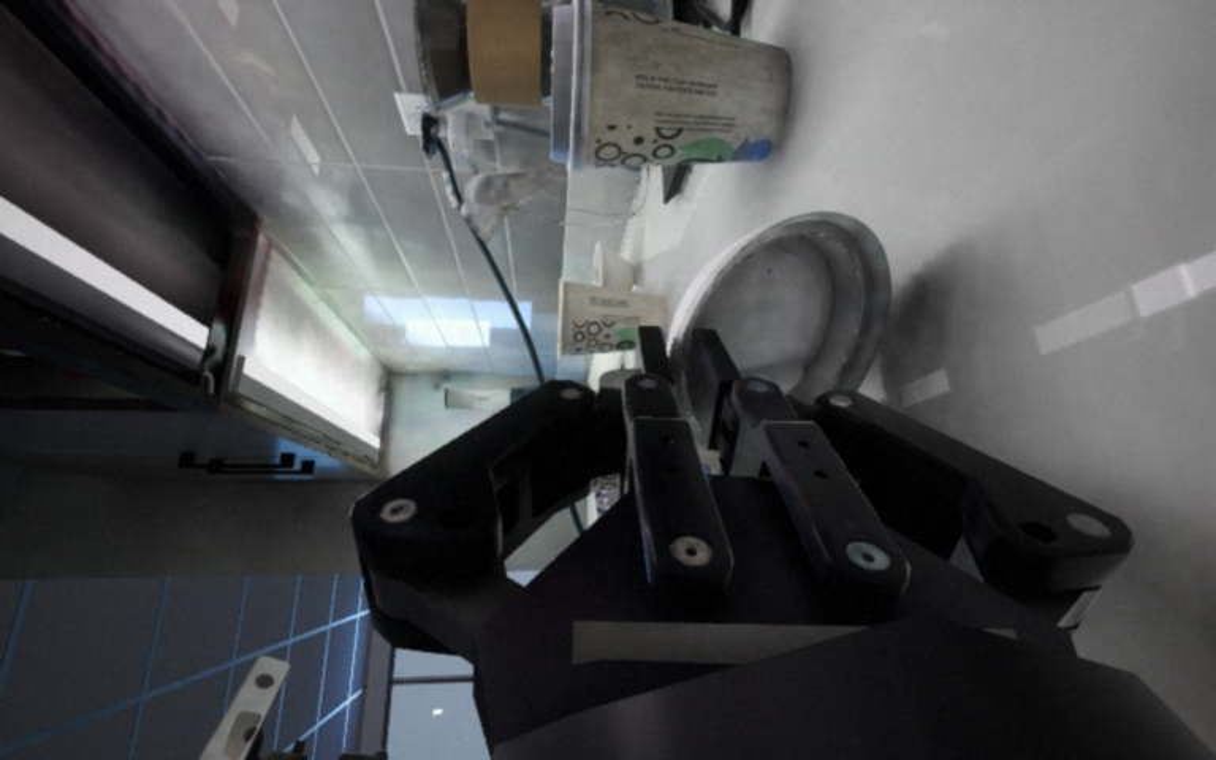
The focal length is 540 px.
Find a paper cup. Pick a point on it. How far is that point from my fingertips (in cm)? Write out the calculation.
Where the fingertips would meet: pixel (673, 356), depth ≈ 17.4 cm
Paper cup: pixel (632, 113), depth ≈ 27.3 cm
Ahead = object depth − fingertip depth = 27.3 − 17.4 = 9.9 cm
Right of the fingertips ≈ -0.9 cm
Down from the fingertips ≈ -12.8 cm
Straight-line distance = √(ahead² + right² + down²) = √(9.9² + (-0.9)² + (-12.8)²) = 16.2 cm
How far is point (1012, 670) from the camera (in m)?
0.04
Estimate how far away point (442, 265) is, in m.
1.06
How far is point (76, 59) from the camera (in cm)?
55.6
